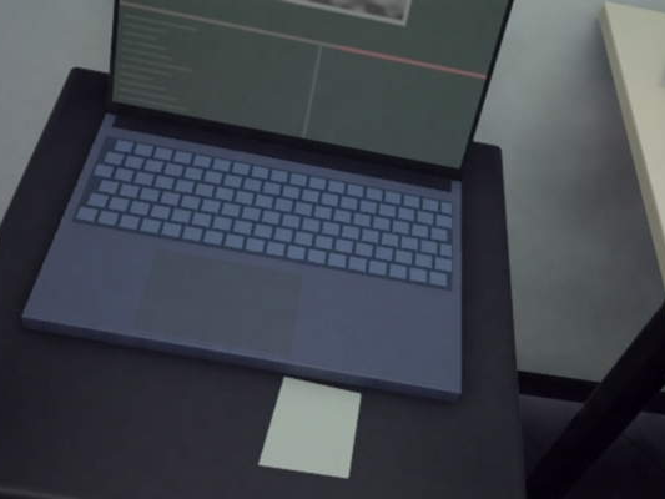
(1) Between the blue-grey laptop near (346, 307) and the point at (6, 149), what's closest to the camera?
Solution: The blue-grey laptop near (346, 307).
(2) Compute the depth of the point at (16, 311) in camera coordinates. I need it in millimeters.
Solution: 742 millimetres.
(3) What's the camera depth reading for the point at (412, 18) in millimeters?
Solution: 833 millimetres.
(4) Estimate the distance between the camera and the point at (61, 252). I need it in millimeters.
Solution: 767 millimetres.
